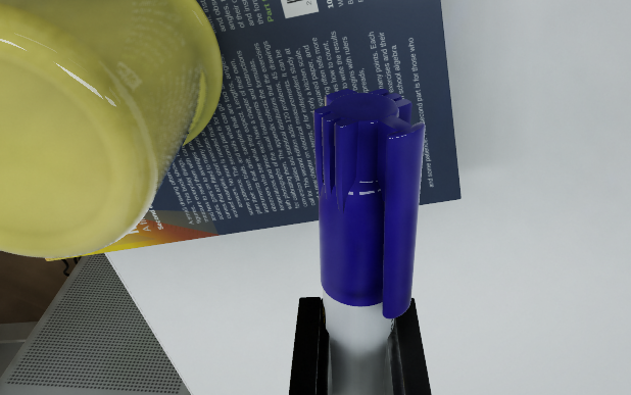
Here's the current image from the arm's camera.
what is distance between the point at column 397, row 266 and the point at column 438, row 144
Options: 27 cm | 17 cm
Answer: 17 cm
Work out how far the point at column 250, row 255 is from the camera's viewpoint.
Options: 76 cm | 35 cm
Answer: 35 cm
Please determine how far apart the point at column 53, row 103 and the point at column 270, row 171 are.
Options: 7 cm | 12 cm
Answer: 12 cm
